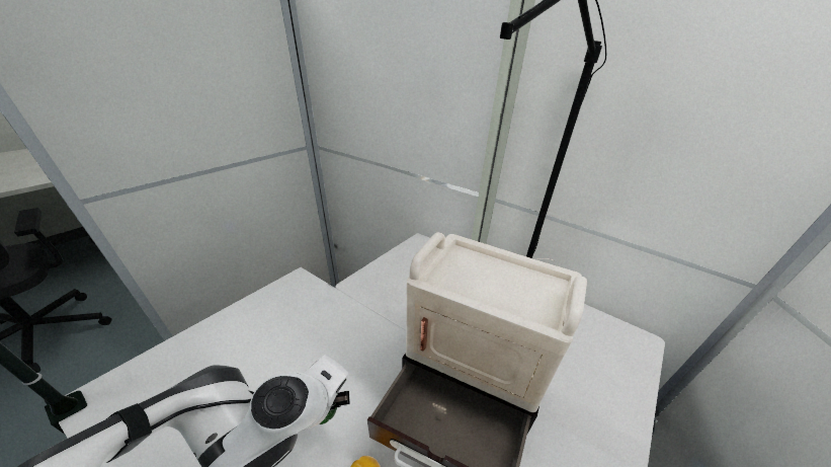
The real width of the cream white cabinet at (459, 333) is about 34 cm.
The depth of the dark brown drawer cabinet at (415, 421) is 77 cm.
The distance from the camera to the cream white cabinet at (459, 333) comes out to 69 cm.
